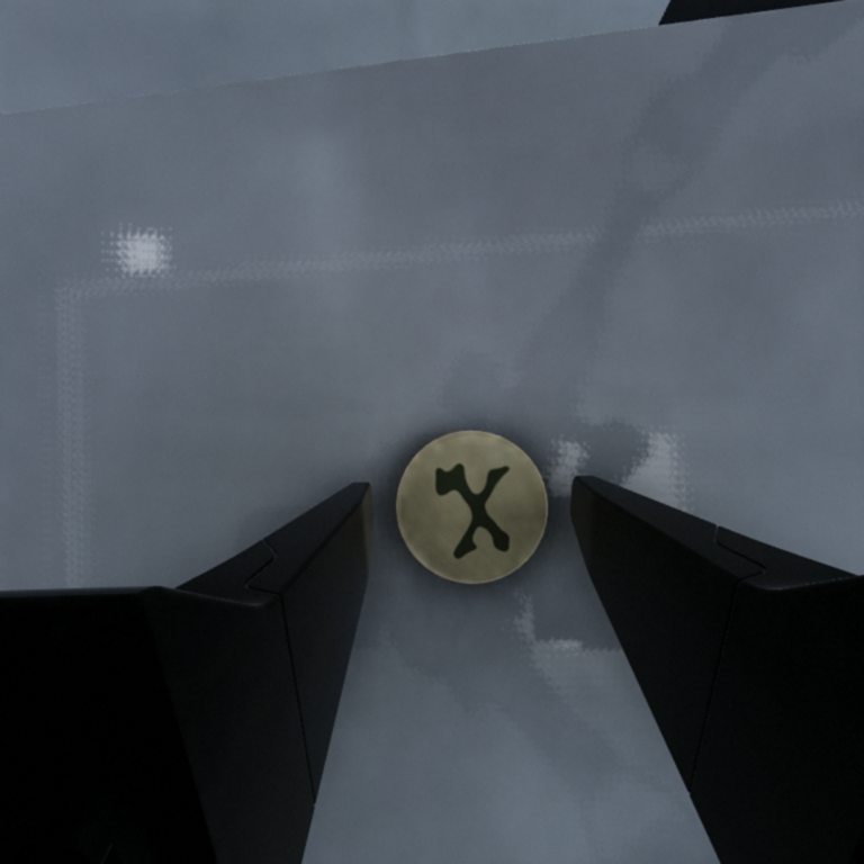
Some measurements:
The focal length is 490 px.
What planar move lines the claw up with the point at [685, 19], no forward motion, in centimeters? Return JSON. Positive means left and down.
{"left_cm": -15.1, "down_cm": -18.8}
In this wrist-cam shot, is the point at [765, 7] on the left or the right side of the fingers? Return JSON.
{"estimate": "right"}
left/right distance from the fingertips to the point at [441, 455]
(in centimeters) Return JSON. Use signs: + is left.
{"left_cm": 0.7}
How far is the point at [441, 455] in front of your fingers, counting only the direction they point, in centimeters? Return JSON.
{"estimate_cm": 0.7}
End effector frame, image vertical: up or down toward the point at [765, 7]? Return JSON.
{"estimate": "up"}
